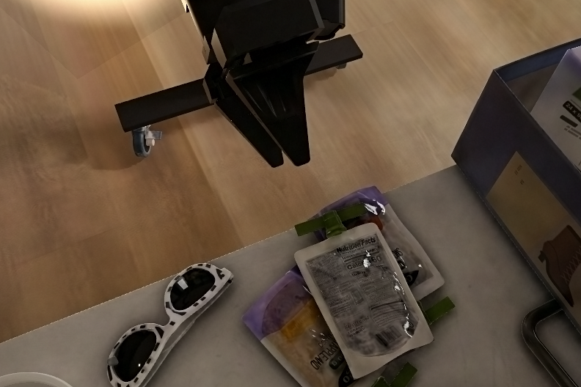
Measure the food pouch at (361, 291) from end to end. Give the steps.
Real span: about 13.0 cm
Endpoints: (323, 214), (395, 360)
Span in pixels = sqrt((395 - 323)^2 + (360 - 214)^2) = 163 px
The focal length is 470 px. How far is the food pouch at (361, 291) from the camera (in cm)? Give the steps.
Depth = focal length * real span / span in pixels = 470 * 13.0 / 163 = 37.5 cm
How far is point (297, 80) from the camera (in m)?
0.302
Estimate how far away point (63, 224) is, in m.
1.042
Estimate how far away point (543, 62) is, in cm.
41.0
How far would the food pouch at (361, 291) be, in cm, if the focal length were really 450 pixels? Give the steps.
Depth = focal length * real span / span in pixels = 450 * 13.0 / 163 = 35.9 cm
